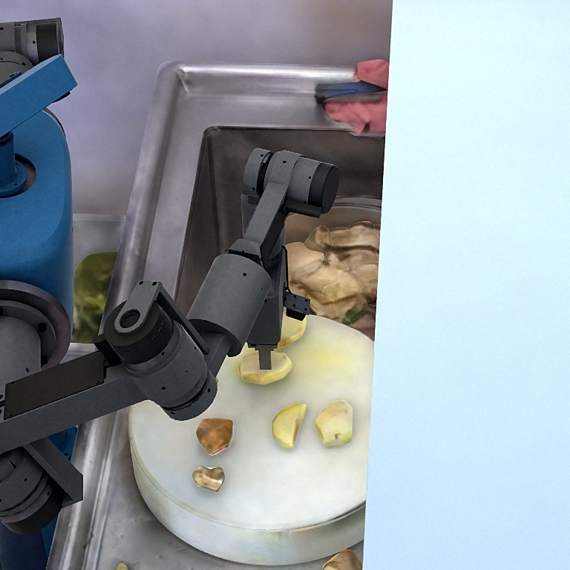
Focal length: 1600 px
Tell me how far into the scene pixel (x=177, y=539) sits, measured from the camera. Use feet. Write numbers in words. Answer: seven feet
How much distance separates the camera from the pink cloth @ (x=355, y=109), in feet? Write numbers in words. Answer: nine feet
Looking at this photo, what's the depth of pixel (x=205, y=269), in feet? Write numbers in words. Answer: nine feet
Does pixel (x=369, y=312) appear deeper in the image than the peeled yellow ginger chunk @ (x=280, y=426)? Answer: yep
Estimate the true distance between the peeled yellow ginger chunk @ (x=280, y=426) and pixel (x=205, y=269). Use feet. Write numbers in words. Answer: two feet
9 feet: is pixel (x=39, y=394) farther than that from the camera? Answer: nope
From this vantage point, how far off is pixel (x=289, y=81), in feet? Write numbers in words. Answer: nine feet
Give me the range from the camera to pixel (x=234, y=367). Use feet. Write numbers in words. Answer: seven feet
